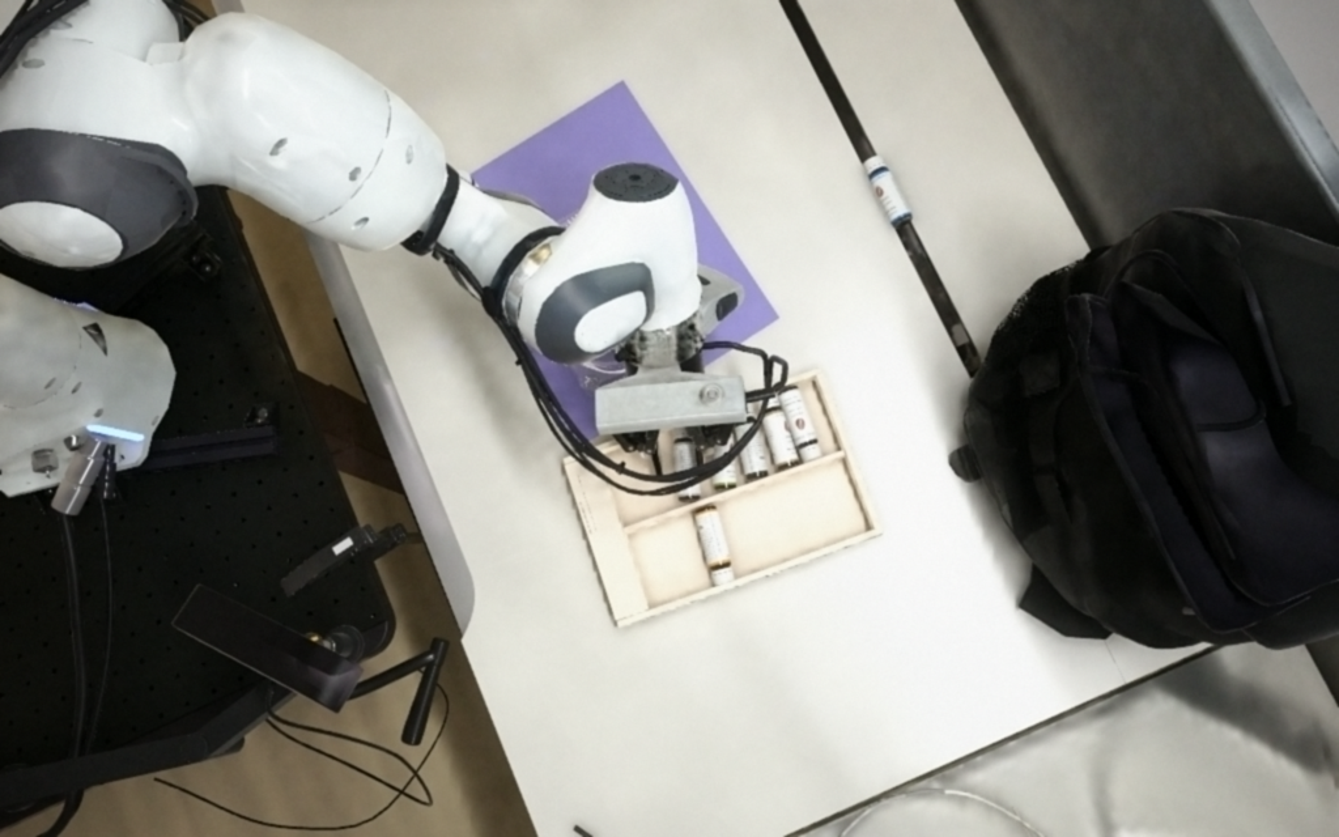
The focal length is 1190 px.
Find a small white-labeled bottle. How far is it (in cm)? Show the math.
Pixel: (793, 403)
Edge pixels: (786, 388), (808, 445)
Span in pixels = sqrt((808 - 786)**2 + (445 - 388)**2) = 61 px
Real span ~ 6.3 cm
Depth = focal length * real span / span in pixels = 1190 * 6.3 / 61 = 122.9 cm
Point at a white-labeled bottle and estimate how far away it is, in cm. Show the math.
Pixel: (706, 530)
Edge pixels: (704, 507), (721, 568)
Span in pixels = sqrt((721 - 704)**2 + (568 - 507)**2) = 63 px
Real span ~ 6.3 cm
Depth = focal length * real span / span in pixels = 1190 * 6.3 / 63 = 119.0 cm
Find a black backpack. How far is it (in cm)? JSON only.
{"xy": [1139, 462], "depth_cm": 85.0}
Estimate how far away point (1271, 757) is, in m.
1.141
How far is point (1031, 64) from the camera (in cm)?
122.3
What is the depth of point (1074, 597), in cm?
113.3
